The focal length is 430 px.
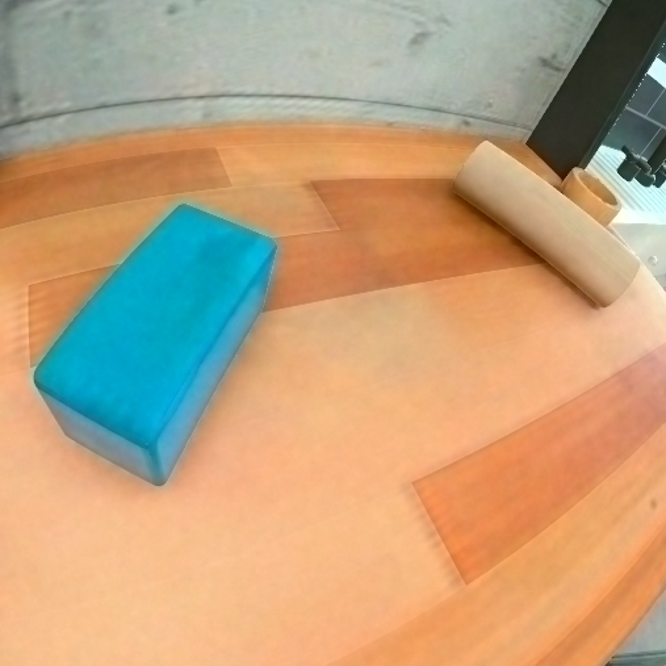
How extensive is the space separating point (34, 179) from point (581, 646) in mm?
239

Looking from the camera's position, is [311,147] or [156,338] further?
[311,147]

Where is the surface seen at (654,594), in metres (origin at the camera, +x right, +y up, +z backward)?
(0.105, -0.085, -0.096)

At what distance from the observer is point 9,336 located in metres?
0.097

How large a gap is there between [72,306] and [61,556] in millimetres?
67

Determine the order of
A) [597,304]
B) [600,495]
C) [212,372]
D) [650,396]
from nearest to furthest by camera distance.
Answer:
[212,372] → [600,495] → [650,396] → [597,304]

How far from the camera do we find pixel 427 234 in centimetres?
16.7

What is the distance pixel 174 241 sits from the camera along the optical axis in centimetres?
9.3

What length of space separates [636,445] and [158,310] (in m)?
0.163

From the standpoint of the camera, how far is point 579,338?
0.515 ft

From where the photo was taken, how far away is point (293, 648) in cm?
7.4

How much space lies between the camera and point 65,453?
0.281 ft

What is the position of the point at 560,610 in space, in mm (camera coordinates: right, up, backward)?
(61, -75, -90)

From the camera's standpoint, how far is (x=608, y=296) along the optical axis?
0.159 m

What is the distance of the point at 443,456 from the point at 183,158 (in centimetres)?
14.5

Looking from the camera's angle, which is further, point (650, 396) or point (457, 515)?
point (650, 396)

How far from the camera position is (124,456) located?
0.077m
